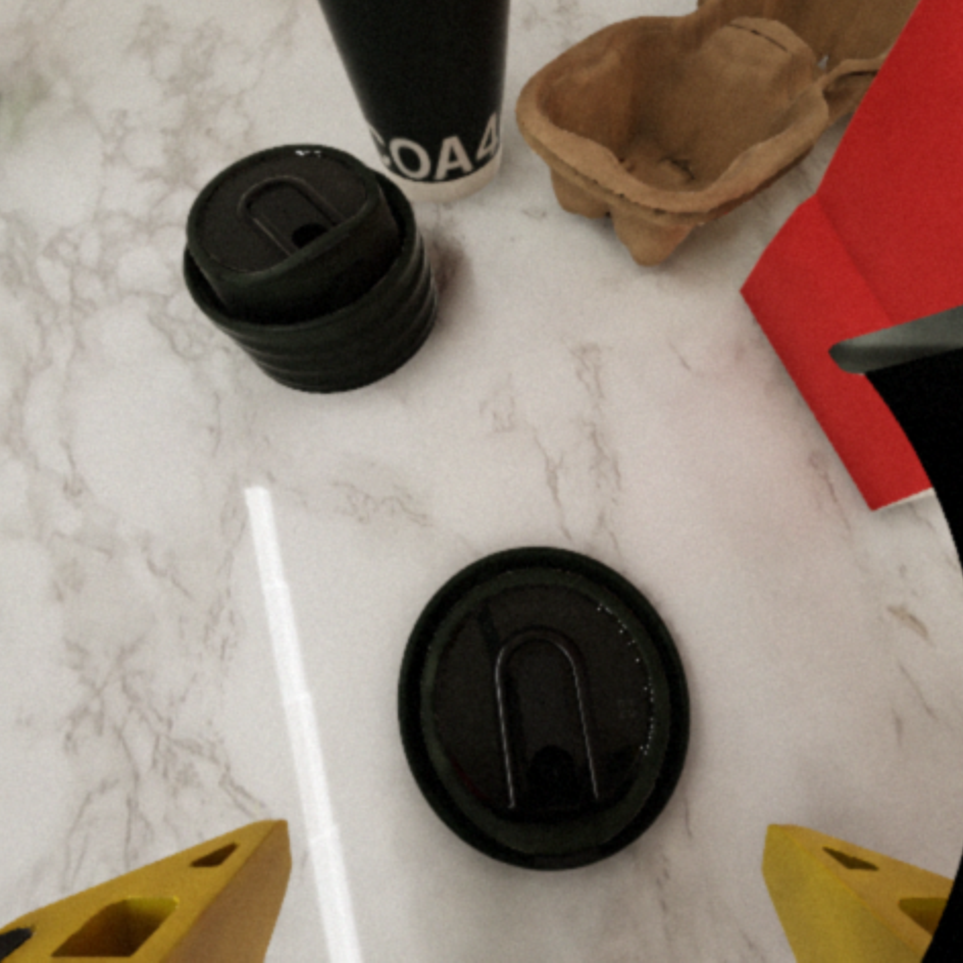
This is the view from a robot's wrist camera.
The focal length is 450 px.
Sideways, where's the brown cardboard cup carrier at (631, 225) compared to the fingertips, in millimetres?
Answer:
50 to the right
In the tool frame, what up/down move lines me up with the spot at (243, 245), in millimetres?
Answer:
134 up
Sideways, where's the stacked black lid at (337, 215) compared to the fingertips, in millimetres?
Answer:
62 to the left
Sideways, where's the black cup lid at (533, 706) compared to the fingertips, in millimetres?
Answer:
4 to the right
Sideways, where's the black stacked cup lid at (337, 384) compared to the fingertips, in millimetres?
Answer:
71 to the left
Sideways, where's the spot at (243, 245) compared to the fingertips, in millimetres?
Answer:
94 to the left
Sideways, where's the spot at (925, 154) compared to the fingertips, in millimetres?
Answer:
102 to the right
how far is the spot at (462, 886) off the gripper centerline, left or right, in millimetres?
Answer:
16 to the left
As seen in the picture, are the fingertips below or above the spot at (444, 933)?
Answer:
above
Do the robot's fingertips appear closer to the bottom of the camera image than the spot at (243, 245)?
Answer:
yes
